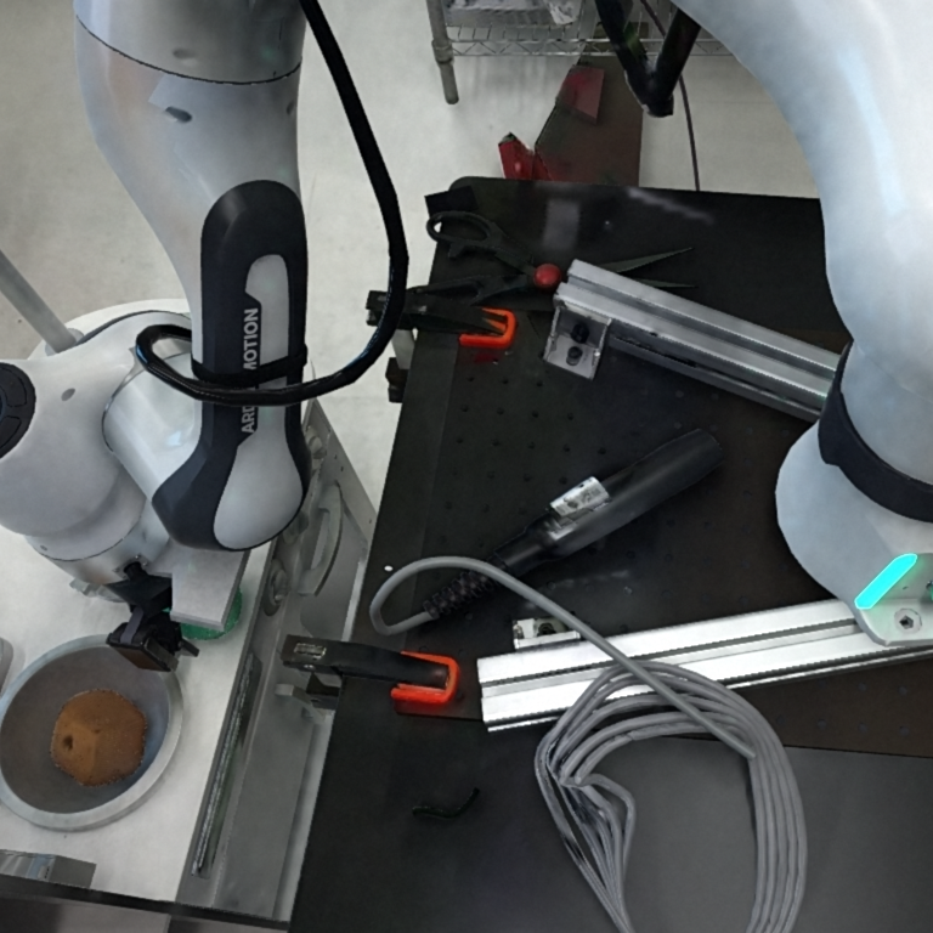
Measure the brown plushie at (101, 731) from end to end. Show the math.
Physical span ~ 8.1 cm
Opposite edges: (88, 785), (111, 691)
Span in the image = sqrt((111 - 88)**2 + (785 - 691)**2) = 97 px
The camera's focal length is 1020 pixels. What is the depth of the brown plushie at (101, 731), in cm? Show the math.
Depth = focal length * physical span / span in the image = 1020 * 8.1 / 97 = 85.2 cm
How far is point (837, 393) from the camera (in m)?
0.536
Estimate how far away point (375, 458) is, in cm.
151.0
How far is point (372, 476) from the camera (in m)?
1.497
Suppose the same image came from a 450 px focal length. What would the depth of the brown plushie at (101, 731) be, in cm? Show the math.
Depth = focal length * physical span / span in the image = 450 * 8.1 / 97 = 37.6 cm
